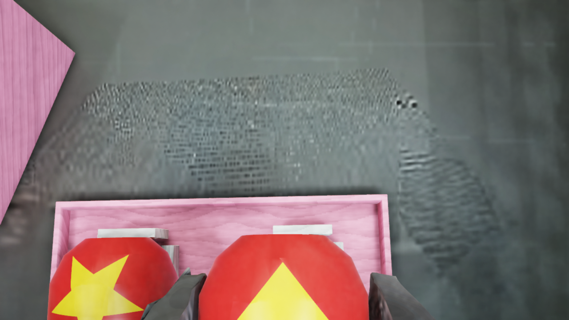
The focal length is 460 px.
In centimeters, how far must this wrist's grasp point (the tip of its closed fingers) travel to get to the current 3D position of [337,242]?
6.1

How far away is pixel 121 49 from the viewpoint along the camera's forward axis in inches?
9.08

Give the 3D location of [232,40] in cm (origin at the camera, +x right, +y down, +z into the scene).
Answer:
(-2.6, -5.9, 22.9)

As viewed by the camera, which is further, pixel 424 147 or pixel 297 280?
pixel 424 147

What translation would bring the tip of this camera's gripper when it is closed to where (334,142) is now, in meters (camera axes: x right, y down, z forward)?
(0.023, -0.045, 0.079)

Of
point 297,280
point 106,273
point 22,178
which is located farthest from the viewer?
point 22,178

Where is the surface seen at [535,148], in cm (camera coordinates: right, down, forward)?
(11.6, -0.5, 21.3)

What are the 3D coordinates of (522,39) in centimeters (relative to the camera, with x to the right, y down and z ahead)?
(11.5, -5.8, 22.3)

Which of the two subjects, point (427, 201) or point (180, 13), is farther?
point (180, 13)

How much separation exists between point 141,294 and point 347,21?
15.7 cm

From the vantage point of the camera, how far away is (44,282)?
21.1 centimetres

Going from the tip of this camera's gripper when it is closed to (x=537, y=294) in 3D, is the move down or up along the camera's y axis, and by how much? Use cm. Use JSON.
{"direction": "down", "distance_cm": 2.2}

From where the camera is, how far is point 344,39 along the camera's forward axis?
0.227 m

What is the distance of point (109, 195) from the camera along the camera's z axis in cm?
21.7

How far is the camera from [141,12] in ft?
0.767

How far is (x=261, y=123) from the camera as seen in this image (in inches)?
8.68

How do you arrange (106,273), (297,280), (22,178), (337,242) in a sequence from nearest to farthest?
1. (297,280)
2. (106,273)
3. (337,242)
4. (22,178)

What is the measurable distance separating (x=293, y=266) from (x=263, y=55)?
139 mm

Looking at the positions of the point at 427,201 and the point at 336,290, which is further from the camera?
the point at 427,201

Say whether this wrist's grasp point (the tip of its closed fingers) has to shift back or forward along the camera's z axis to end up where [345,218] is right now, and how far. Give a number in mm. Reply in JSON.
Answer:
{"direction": "forward", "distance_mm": 66}

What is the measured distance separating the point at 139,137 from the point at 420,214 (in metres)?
0.137

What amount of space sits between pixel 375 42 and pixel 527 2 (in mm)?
77

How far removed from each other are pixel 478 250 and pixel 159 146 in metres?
0.154

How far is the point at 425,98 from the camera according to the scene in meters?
0.220

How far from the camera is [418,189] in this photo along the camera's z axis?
21.2 centimetres

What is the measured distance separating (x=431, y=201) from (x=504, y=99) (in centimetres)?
6.1

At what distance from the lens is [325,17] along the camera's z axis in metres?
0.229
